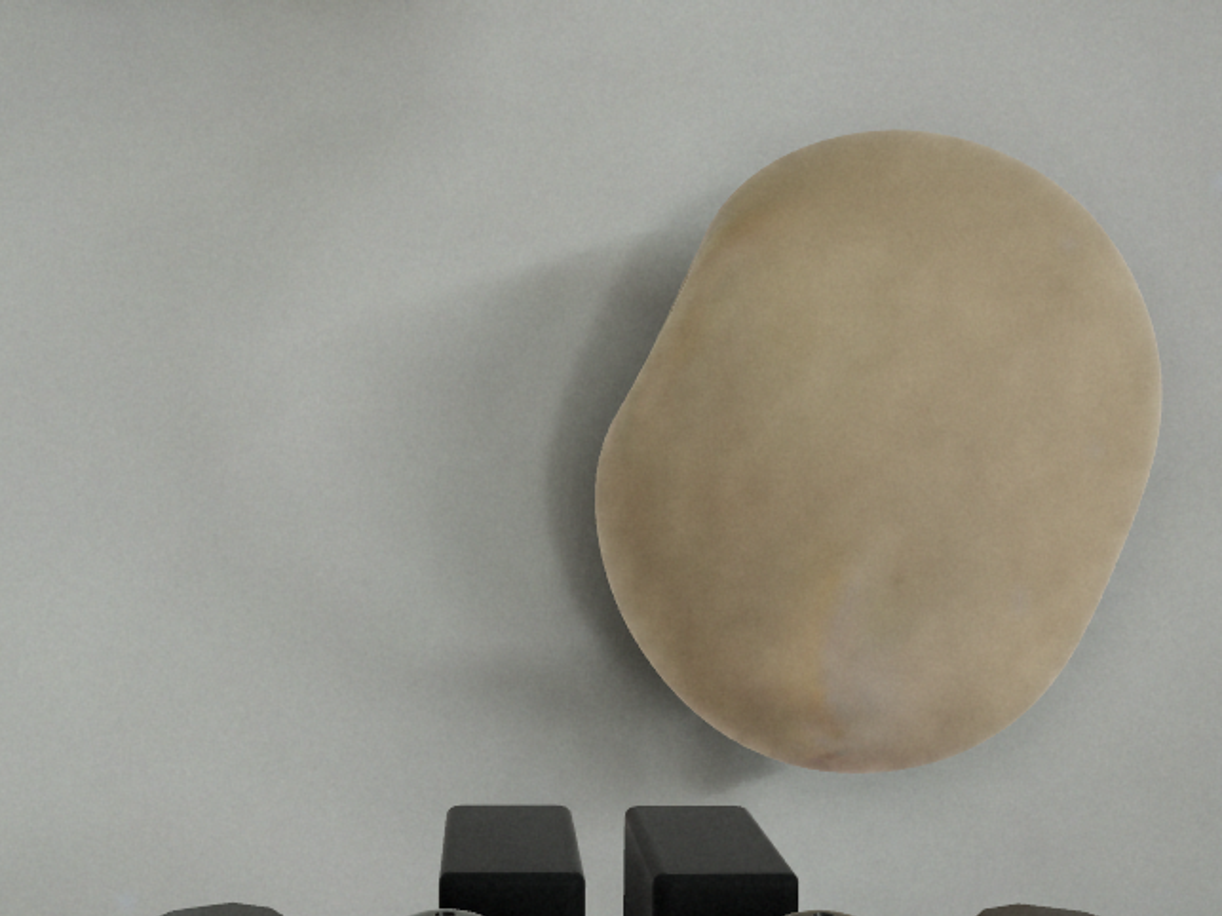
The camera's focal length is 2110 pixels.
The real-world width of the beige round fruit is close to 0.05 metres.
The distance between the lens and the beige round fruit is 0.18 metres.
